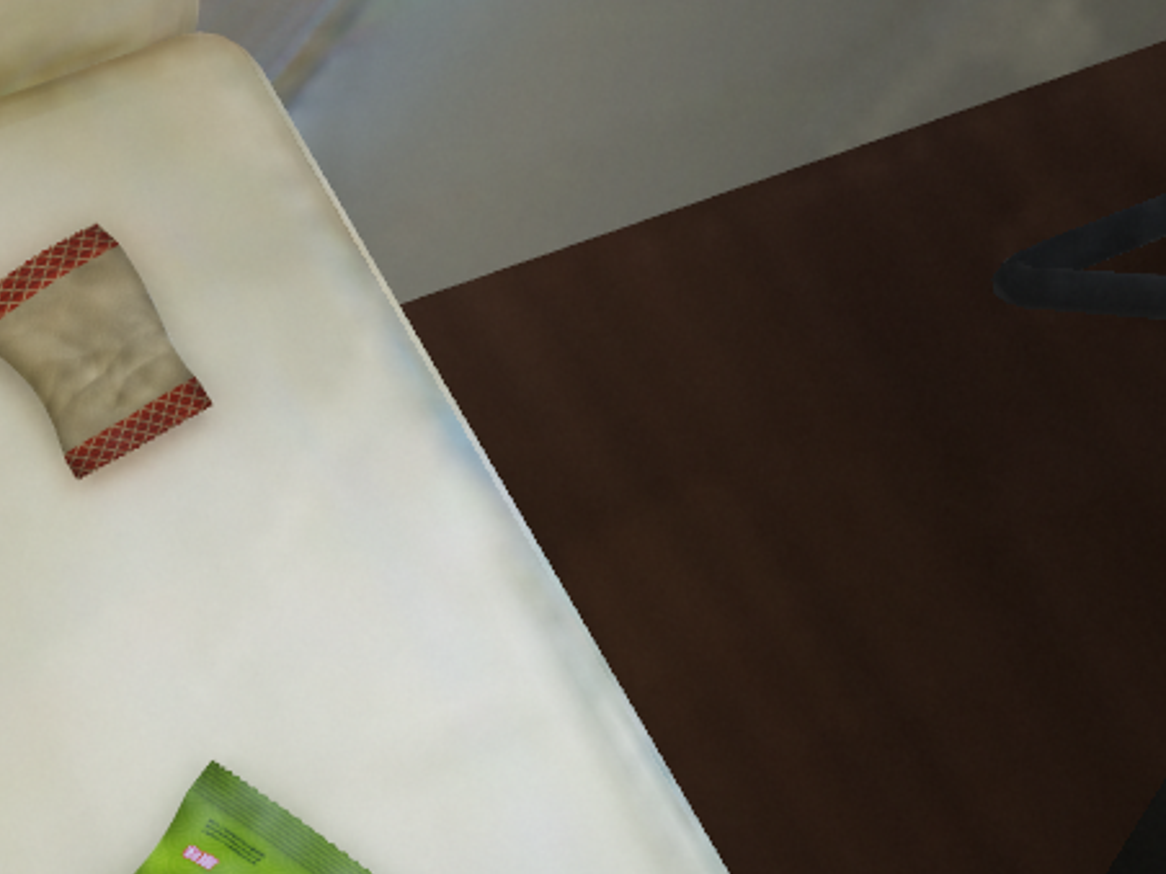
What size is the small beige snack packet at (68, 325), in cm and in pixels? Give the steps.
Real span ≈ 7.6 cm
Opposite edges: (26, 261), (146, 442)
Span in pixels = √((146 - 26)² + (442 - 261)²) = 217 px
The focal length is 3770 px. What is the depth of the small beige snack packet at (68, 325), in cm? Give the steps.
Distance = focal length · real span / span in pixels = 3770 · 7.6 / 217 = 132.0 cm
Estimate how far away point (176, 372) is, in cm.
124.9
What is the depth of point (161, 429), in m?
1.243
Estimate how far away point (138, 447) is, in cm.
123.9
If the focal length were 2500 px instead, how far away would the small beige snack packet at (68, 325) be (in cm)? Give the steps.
Distance = focal length · real span / span in pixels = 2500 · 7.6 / 217 = 87.6 cm
